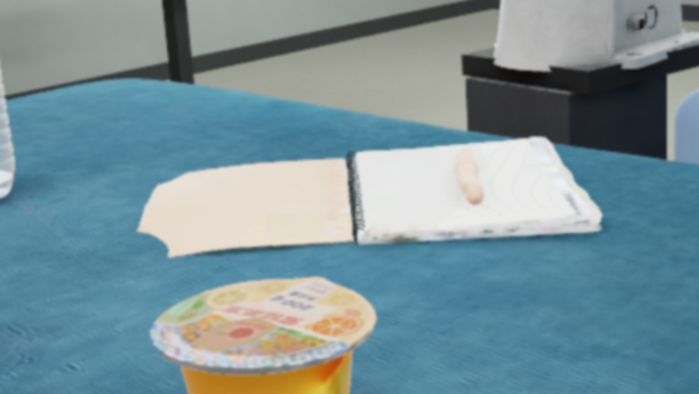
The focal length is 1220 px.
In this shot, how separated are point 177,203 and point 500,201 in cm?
22.8

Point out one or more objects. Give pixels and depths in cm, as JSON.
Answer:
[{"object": "orange jelly cup", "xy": [258, 345], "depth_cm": 47.2}, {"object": "spiral notebook", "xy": [417, 195], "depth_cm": 82.9}]

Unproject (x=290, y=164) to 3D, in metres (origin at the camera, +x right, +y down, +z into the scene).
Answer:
(-0.046, -0.025, 0.946)

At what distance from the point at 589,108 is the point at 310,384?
755mm

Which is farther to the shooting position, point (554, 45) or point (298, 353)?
point (554, 45)

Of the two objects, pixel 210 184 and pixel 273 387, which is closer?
pixel 273 387

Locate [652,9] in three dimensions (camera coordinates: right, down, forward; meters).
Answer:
(0.298, -0.184, 1.217)

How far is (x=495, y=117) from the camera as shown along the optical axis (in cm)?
123.3

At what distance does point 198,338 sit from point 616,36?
2.588 ft

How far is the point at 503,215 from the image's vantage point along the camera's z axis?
2.539 ft

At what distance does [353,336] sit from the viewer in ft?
1.559

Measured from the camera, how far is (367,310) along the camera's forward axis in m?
0.501

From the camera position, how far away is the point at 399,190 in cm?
84.2

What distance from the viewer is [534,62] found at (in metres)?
1.180

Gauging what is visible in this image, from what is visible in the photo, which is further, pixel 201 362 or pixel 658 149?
pixel 658 149

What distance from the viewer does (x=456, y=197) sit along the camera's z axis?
0.821m

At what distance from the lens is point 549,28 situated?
46.11 inches
